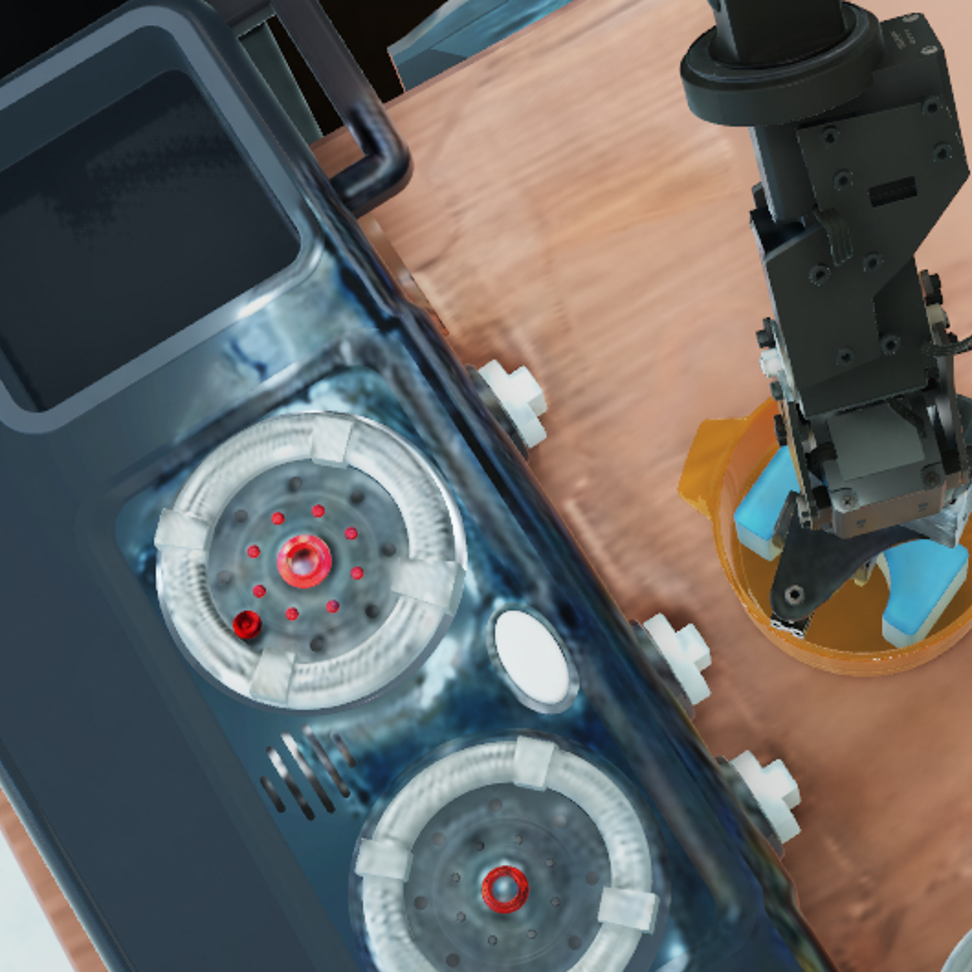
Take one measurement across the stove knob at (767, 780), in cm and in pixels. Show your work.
True size ~ 2.7 cm
Edge pixels: (749, 752), (799, 829)
Size in pixels = sqrt((799 - 749)**2 + (829 - 752)**2) = 92 px
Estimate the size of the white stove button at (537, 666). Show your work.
True size ~ 3.0 cm
Edge pixels: (503, 614), (560, 700)
Size in pixels = sqrt((560 - 503)**2 + (700 - 614)**2) = 103 px
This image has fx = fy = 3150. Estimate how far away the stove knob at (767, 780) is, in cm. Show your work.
Depth = focal length * true size / size in pixels = 3150 * 2.7 / 92 = 92.4 cm
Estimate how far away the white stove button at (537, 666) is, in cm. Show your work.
Depth = focal length * true size / size in pixels = 3150 * 3.0 / 103 = 91.7 cm
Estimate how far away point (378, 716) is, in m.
0.910
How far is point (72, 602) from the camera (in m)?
0.923
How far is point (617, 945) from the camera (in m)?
0.882
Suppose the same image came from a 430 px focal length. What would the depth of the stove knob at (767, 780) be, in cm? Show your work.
Depth = focal length * true size / size in pixels = 430 * 2.7 / 92 = 12.6 cm
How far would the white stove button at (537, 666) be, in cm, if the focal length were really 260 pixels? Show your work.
Depth = focal length * true size / size in pixels = 260 * 3.0 / 103 = 7.6 cm
